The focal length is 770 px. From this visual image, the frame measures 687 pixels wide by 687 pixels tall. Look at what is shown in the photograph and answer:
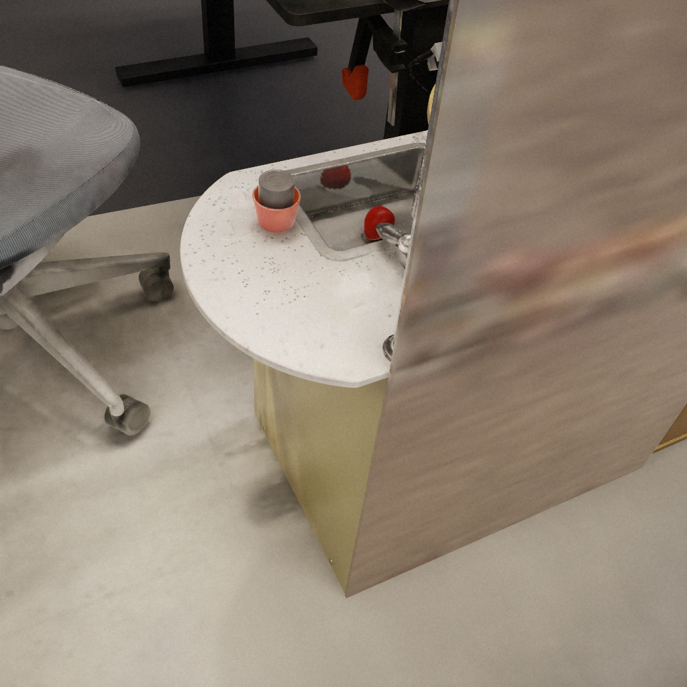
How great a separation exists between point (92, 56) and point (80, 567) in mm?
1616

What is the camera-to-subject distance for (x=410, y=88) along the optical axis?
1.298 m

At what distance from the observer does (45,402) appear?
56.22 inches

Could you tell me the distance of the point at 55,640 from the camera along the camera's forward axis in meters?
1.144

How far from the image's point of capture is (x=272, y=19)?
250.8 cm

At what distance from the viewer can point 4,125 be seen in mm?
1229

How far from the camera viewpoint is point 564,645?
1207mm

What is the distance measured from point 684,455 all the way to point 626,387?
44.6cm

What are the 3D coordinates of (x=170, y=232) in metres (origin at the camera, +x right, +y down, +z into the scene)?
(-0.397, -0.255, 1.773)

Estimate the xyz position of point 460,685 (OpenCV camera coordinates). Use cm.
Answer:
(17.5, 51.1, 115.2)

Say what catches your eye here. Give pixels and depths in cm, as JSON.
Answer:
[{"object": "tap lever", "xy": [384, 232], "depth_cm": 91.6}, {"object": "chair", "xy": [82, 162], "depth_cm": 120.8}]

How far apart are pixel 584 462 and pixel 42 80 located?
3.798 feet

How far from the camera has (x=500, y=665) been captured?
117.8 cm

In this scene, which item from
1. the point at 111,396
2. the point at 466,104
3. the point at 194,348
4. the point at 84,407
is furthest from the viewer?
the point at 194,348

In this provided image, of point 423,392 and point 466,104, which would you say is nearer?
point 466,104

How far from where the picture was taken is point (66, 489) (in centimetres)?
131.2

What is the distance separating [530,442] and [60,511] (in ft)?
2.537

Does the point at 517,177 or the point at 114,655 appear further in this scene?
the point at 114,655
